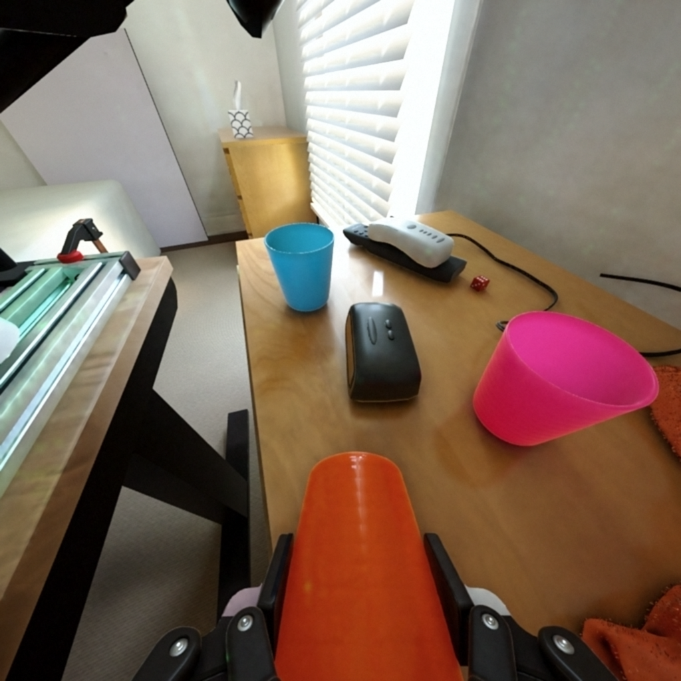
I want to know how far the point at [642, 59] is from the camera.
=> 27.9 cm
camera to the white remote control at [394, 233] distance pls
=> 33.9 cm
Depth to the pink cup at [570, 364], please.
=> 17.9 cm
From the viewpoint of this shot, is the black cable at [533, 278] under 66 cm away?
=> yes
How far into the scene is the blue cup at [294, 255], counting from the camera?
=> 23.3 cm
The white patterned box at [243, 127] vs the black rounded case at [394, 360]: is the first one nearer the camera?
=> no
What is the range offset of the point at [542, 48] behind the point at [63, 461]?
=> 14.7 cm
